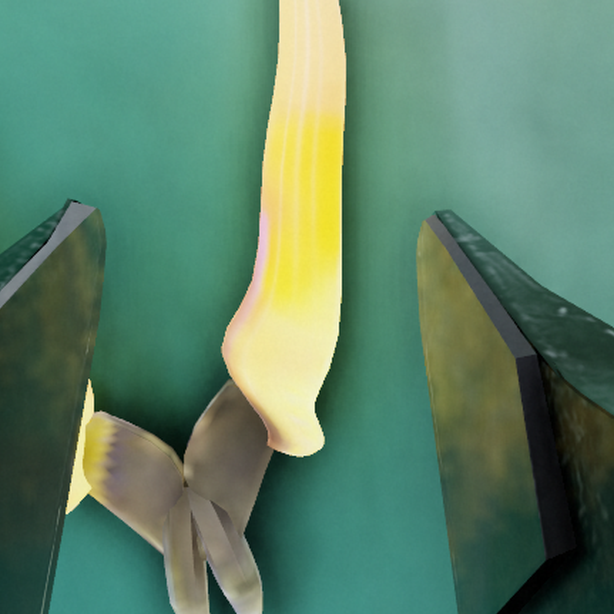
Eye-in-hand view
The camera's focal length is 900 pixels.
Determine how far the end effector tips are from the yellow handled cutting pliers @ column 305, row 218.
around 16 mm
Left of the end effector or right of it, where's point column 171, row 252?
left
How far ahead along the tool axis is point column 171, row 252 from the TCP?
around 10 mm
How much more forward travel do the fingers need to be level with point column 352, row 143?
around 27 mm
